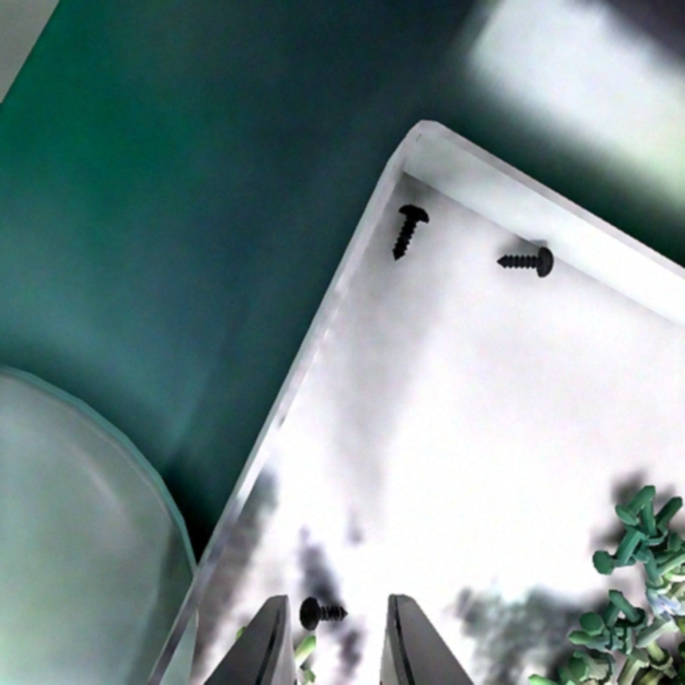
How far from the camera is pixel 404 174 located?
0.093 metres

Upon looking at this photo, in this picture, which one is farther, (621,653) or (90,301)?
(621,653)

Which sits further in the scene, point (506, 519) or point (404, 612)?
point (506, 519)

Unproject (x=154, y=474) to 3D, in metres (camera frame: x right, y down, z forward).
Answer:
(-0.032, 0.023, 0.092)

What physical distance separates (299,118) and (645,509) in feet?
0.325

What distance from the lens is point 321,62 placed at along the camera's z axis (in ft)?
0.297

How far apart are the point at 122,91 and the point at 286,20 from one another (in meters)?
0.029

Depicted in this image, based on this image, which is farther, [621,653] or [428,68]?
[621,653]

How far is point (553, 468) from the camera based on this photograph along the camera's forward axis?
4.20 inches

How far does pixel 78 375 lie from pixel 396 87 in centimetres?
7.3

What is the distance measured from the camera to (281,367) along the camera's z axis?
9.6cm

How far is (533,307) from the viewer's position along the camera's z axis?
10.1 cm

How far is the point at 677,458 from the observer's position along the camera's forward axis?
11.2 centimetres

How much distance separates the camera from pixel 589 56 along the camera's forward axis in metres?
0.099

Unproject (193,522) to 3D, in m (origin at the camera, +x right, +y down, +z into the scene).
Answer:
(-0.027, 0.032, 0.097)

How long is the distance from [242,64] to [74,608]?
0.088 meters

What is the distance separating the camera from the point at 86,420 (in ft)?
0.279
